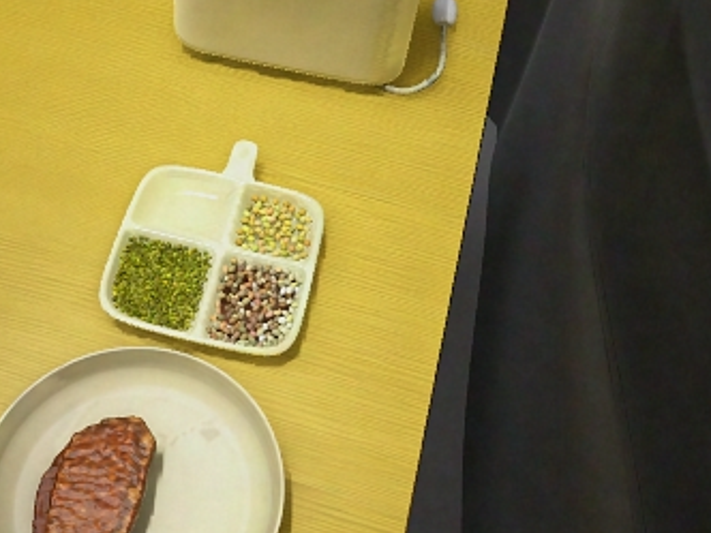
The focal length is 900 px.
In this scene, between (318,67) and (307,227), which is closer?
(307,227)

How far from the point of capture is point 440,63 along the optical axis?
904 mm

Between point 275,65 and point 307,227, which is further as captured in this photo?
point 275,65

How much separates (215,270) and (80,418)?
157mm

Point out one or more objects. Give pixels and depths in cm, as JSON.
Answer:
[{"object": "white sectioned dish", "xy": [219, 210], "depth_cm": 77.4}, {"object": "reddish-brown steak", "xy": [86, 491], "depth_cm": 60.3}]

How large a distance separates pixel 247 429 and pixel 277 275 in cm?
13.7

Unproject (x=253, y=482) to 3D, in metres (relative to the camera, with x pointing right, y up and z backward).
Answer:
(-0.074, -0.157, -0.656)

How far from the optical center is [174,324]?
0.704 metres

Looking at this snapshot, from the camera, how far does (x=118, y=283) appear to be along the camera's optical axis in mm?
712

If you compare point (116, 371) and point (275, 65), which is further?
point (275, 65)

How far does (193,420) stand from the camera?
0.674 m

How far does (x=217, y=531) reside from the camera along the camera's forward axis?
635mm

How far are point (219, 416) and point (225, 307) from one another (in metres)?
0.088

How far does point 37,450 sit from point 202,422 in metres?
0.121

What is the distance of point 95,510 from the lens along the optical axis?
0.598m

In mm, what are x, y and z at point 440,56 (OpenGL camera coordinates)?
(85, 212, -912)

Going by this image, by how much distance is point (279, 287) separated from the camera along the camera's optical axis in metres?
0.738

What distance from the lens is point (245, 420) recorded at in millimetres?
672
